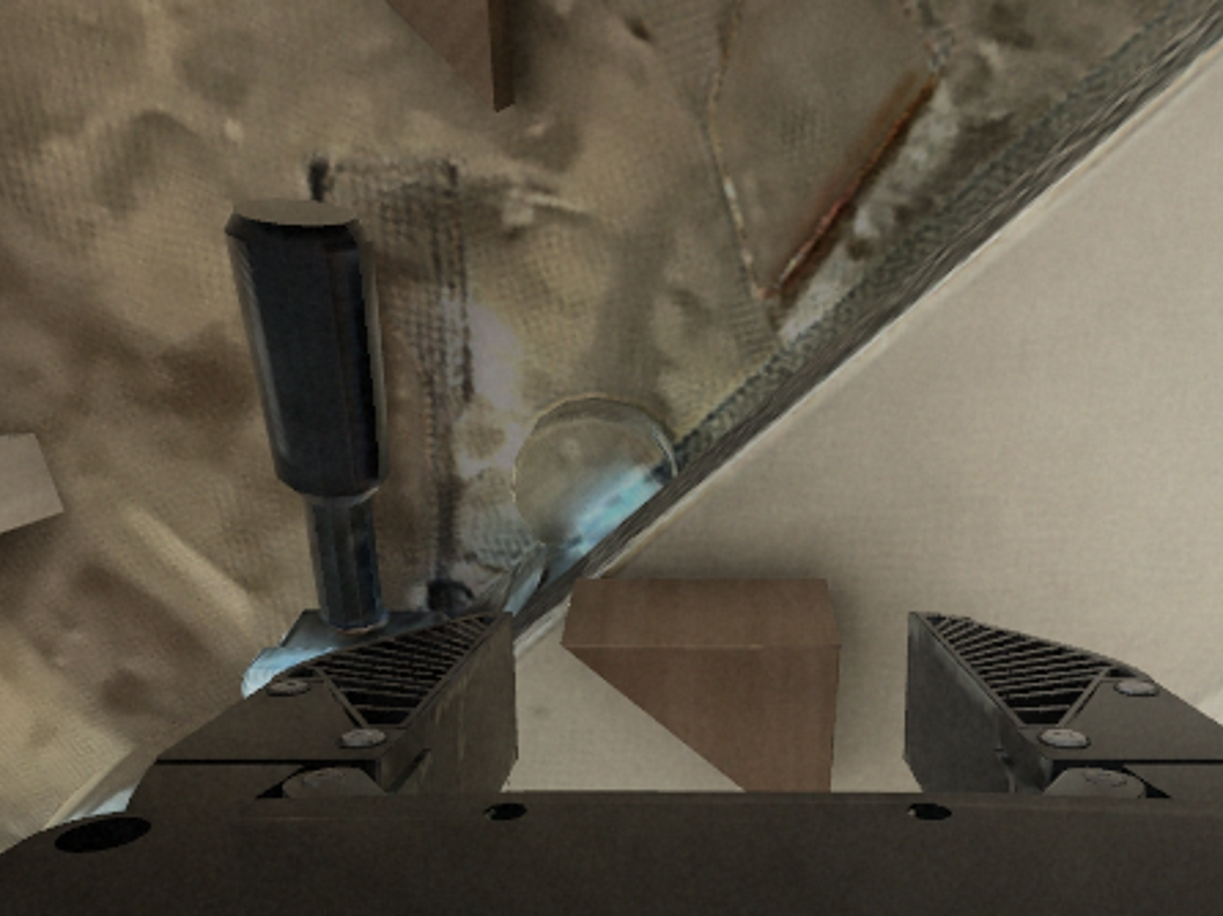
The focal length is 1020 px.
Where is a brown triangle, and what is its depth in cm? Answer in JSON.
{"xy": [763, 689], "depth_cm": 18.6}
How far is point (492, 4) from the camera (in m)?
0.214
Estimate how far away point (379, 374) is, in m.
0.223
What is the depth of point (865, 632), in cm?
21.0
